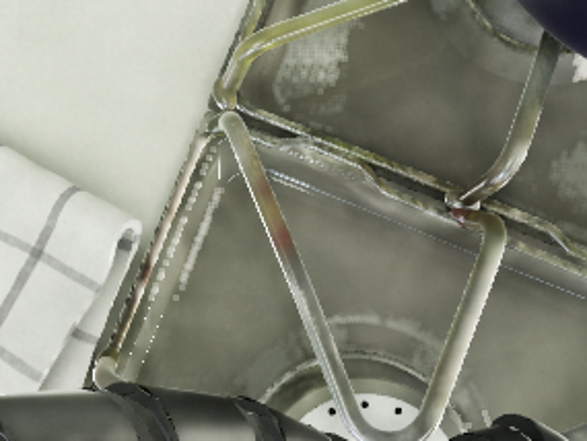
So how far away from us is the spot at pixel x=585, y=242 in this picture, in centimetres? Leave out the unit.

26.6

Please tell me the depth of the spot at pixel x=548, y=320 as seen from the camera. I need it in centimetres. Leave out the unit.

26.3

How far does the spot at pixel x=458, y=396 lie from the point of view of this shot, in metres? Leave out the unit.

0.248

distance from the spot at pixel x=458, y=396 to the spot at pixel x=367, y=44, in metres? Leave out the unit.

0.154

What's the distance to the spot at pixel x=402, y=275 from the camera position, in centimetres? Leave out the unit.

25.7

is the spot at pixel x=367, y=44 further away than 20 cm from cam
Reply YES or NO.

YES

